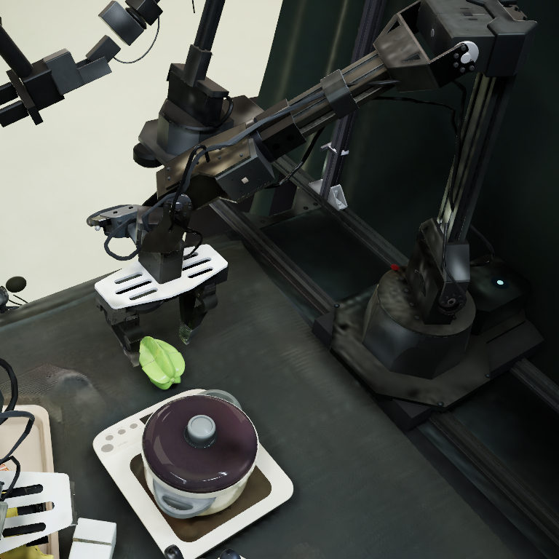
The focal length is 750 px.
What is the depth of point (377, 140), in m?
1.104
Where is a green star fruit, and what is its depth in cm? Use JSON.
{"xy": [158, 354], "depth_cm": 87.8}
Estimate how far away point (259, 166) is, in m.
0.690
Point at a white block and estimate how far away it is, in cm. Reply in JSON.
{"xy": [85, 528], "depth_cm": 71.3}
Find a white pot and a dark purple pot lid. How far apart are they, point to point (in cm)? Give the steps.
White pot: at (168, 498), depth ≈ 70.3 cm
Dark purple pot lid: at (183, 444), depth ≈ 71.9 cm
Offset across the image ≈ 4.8 cm
Depth offset = 71.9 − 70.3 = 1.6 cm
Distance = √(offset across the image² + depth offset²) = √(4.8² + 1.6²) = 5.1 cm
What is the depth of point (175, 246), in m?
0.760
